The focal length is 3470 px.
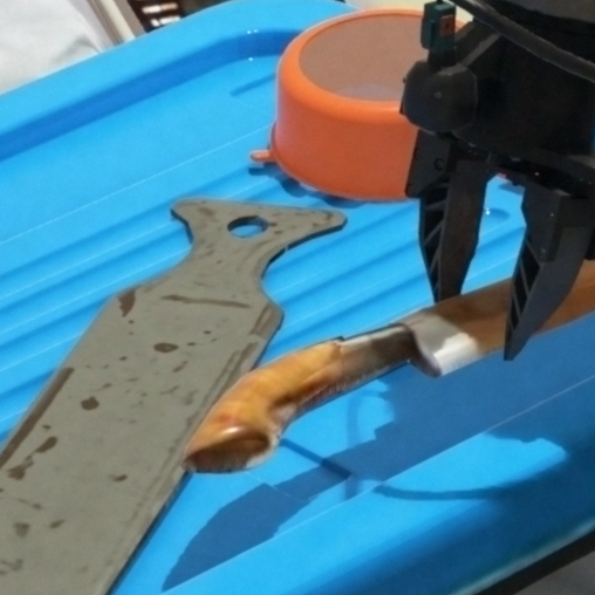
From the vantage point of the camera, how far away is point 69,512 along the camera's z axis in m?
1.544

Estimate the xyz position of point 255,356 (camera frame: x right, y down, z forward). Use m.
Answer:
(-0.020, 0.028, 1.659)

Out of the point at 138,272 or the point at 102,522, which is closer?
the point at 102,522

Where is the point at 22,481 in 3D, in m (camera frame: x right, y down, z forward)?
(-0.124, 0.083, 1.568)

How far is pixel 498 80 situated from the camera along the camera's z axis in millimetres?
1539

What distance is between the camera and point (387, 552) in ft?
4.902

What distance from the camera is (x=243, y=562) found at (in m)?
1.488

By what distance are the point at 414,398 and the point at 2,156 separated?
35.3cm

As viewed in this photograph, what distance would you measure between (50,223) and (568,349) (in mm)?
297

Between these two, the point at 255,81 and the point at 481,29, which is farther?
the point at 255,81

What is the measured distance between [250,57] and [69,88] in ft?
0.376

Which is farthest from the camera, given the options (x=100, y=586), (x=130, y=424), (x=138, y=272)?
(x=138, y=272)

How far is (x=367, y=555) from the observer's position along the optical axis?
4.888 feet

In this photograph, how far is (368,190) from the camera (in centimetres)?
180.1

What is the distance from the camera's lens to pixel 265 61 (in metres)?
1.978

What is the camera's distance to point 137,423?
1608 mm

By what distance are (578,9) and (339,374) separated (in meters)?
0.194

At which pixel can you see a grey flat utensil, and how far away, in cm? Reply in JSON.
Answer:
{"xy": [144, 349], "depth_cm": 166.8}

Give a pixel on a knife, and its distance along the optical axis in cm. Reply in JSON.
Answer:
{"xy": [248, 408], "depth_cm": 149.9}
